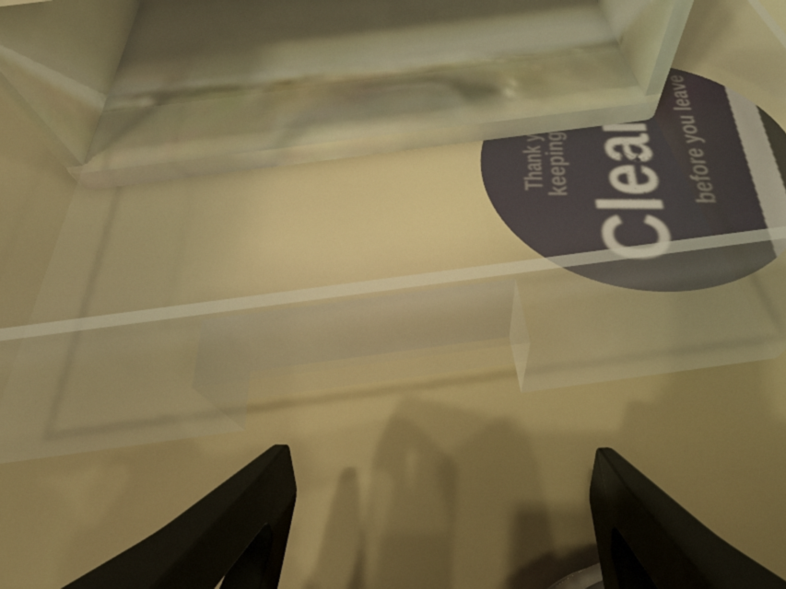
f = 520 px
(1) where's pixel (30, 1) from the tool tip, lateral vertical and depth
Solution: 11.5 cm left, 8.8 cm up and 8.3 cm forward in the gripper frame.
